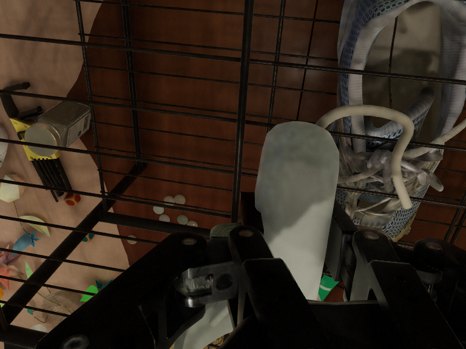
- the black metal rack near column 12, row 303 vs the trainer near column 405, row 168 nearest fingers: trainer
